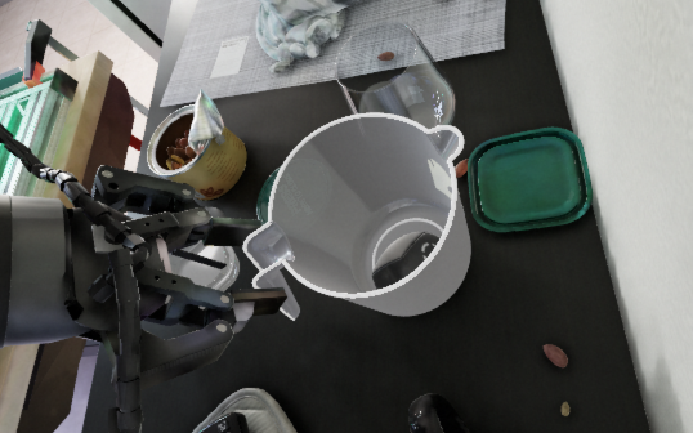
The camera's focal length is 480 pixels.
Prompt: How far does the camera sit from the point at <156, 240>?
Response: ~28.7 cm

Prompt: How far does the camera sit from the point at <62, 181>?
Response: ~26.6 cm

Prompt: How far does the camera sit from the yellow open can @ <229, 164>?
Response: ~51.3 cm

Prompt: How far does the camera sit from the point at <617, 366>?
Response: ~31.0 cm

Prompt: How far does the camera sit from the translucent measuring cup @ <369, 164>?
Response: ~37.7 cm

